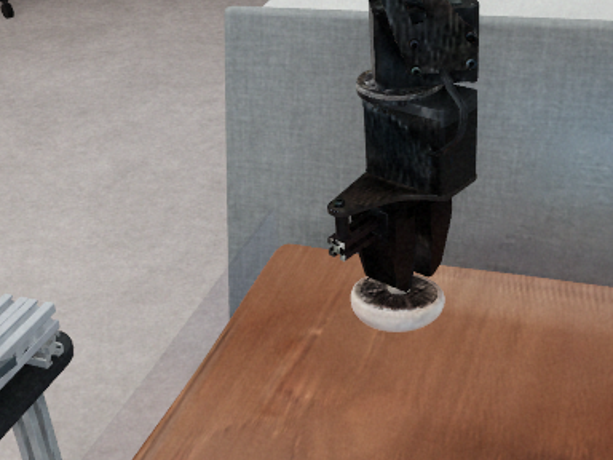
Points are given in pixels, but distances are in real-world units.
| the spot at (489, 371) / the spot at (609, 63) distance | 22.4 centimetres |
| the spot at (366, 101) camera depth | 43.2 centimetres |
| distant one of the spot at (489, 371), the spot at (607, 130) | The spot at (607, 130) |
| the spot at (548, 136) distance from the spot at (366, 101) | 26.2 centimetres |
